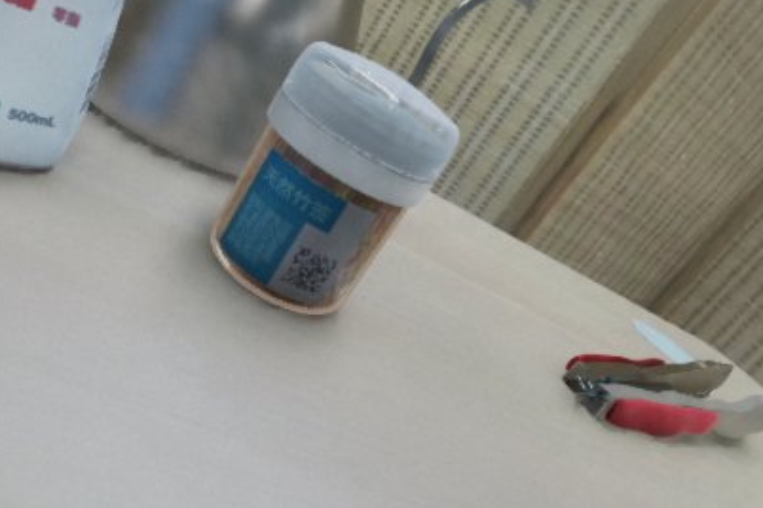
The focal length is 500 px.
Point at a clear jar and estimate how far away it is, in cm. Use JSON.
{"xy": [310, 247], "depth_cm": 18.0}
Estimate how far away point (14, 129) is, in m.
0.164
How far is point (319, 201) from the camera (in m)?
0.174
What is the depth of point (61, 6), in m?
0.154
